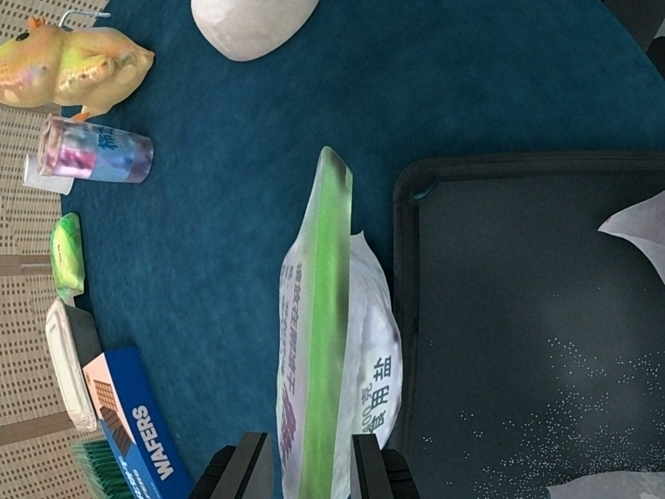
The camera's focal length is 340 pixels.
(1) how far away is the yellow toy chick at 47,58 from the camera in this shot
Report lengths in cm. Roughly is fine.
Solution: 22 centimetres
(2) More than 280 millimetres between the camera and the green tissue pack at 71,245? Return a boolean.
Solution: true
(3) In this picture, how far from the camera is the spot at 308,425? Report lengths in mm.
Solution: 66 millimetres
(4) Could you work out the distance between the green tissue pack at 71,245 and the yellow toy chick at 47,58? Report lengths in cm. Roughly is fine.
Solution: 26 centimetres
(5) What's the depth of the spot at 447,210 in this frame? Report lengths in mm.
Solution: 171 millimetres
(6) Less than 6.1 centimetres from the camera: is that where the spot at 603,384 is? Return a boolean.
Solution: false
